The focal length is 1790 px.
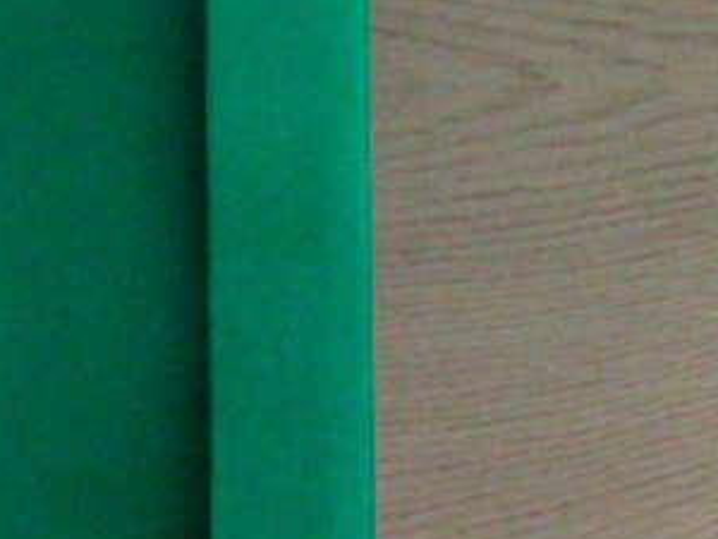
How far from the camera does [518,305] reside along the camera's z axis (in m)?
0.67

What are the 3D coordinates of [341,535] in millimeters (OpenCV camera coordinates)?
(-1, 20, 137)

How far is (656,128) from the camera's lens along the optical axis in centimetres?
70.3

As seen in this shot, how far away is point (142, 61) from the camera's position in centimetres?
14.6

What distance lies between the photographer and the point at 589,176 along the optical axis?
0.68 meters

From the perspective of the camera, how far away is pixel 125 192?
0.15 meters

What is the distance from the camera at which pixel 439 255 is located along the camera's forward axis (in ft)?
2.11

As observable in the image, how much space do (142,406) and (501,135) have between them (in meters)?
0.52

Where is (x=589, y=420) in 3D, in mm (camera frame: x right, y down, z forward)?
(89, 58, 691)

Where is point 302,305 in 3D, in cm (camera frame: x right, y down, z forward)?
(-0.4, 0.3, 13.5)

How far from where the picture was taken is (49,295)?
0.486 feet

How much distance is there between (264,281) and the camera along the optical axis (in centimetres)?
13.5

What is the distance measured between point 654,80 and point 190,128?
573 mm

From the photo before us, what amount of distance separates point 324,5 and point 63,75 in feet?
0.08

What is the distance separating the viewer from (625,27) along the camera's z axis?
690mm
